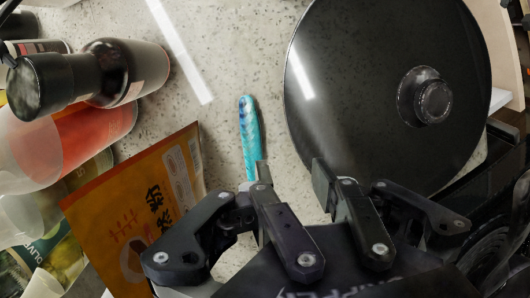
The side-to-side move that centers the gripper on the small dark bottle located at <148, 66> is 10.2 centimeters to the left.
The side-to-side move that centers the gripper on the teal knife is 2.6 centimeters to the left.
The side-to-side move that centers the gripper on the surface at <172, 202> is 8.6 centimeters to the left.
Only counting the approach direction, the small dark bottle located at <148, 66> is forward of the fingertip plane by 3.1 centimeters.
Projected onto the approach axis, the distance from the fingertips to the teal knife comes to 6.8 centimeters.
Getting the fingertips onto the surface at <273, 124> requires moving 0.1 centimeters to the left, 1.3 centimeters up and 8.0 centimeters forward.
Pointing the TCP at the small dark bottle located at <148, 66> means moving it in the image up.
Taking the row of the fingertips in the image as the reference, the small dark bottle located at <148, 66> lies above it.
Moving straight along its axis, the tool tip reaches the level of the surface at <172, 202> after 1.1 centimeters.
